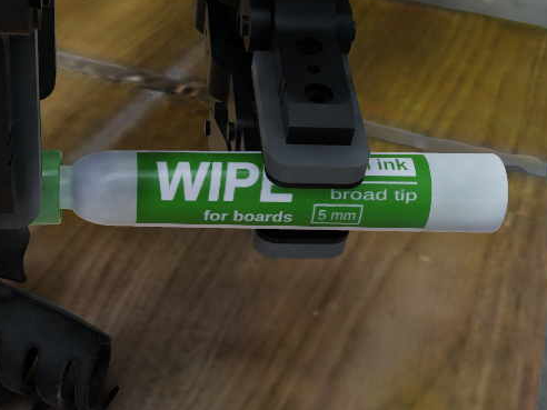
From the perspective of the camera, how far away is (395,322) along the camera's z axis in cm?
37.4

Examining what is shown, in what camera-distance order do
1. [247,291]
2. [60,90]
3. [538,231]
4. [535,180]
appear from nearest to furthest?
[247,291] < [538,231] < [535,180] < [60,90]

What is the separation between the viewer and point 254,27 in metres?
0.222

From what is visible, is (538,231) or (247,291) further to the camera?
(538,231)

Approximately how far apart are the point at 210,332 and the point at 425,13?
396 mm

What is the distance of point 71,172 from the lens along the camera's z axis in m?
0.203

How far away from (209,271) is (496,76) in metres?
0.286

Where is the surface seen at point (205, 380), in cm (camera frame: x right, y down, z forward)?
(-2.4, 6.1, 33.6)

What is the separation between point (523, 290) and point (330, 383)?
0.107 m

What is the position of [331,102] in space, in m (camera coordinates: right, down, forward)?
(0.012, -0.022, 0.204)

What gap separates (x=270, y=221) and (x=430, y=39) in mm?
460

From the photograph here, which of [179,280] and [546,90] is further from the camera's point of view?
[546,90]

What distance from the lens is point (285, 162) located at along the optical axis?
0.199 m

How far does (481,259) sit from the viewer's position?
0.418 metres

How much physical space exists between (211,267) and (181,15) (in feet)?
0.933

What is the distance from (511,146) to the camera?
517 millimetres

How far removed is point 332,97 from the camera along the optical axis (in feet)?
0.676

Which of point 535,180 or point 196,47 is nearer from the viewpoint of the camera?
point 535,180

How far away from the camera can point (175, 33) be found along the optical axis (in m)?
0.604

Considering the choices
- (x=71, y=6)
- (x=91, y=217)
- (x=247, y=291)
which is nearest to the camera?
(x=91, y=217)

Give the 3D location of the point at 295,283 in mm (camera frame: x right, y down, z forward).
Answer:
(9, 32, 389)

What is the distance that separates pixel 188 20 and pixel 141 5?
3.8cm

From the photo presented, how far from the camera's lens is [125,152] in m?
0.205
